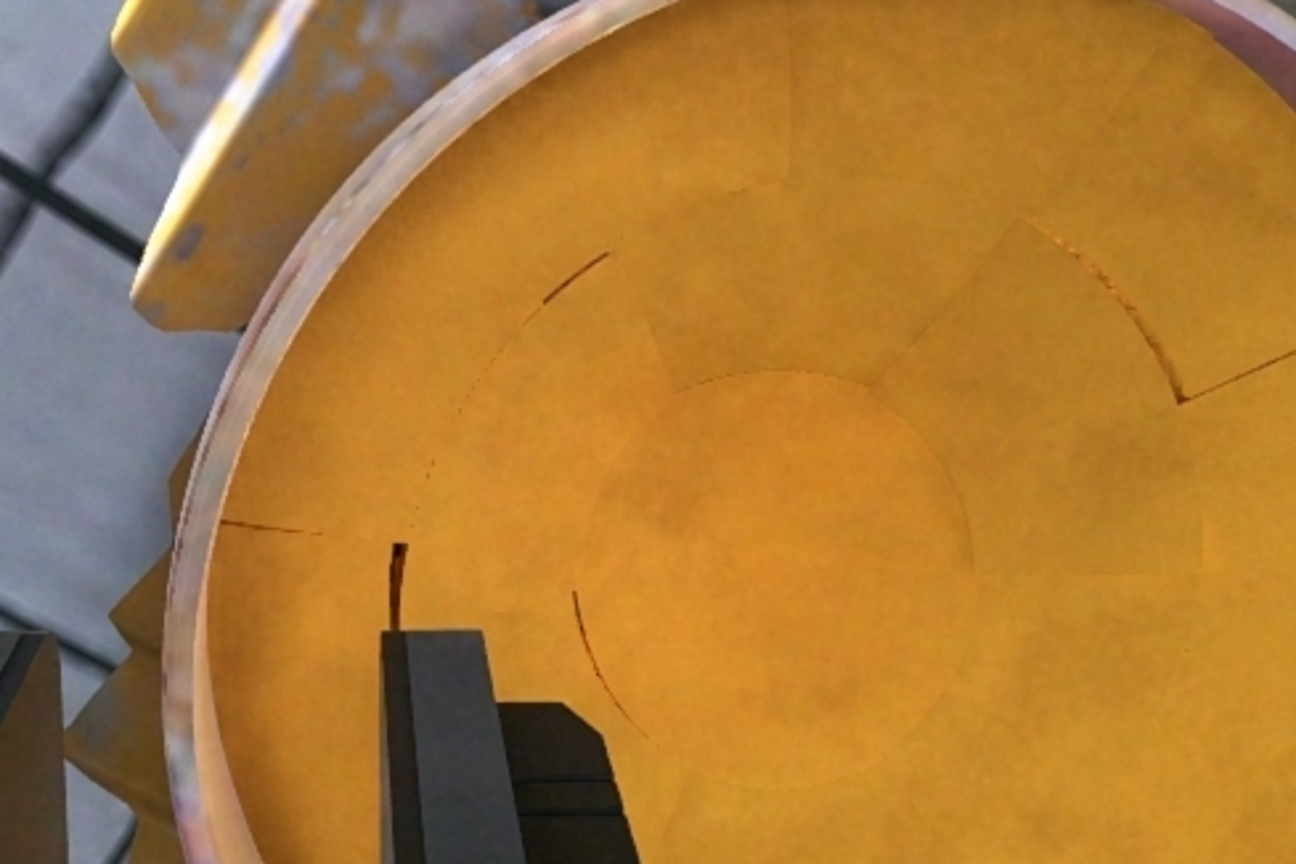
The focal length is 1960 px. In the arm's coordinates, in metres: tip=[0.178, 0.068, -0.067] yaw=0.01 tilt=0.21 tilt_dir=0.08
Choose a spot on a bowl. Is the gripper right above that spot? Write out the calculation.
Bowl: at (1217, 3)
Where the gripper would land: (182, 698)
Offset right in the image ≈ 0.080 m
Offset up in the image ≈ 0.050 m
Image right, in the arm's axes = (cos(yaw), sin(yaw)) = (cos(0.01), sin(0.01)) = (1.000, 0.010)
Image up, in the arm's axes = (-sin(yaw), cos(yaw)) = (-0.010, 1.000)
Move = offset right · image right + offset up · image up = 0.080 · (1.000, 0.010) + 0.050 · (-0.010, 1.000) = (0.080, 0.051) m
Target = tip + move = (0.178, 0.068) + (0.080, 0.051) = (0.258, 0.119) m
Distance to move = √(0.080² + 0.051²) = 0.095 m
Lined up (within 0.02 m)? 0.095 ≥ 0.02, so no
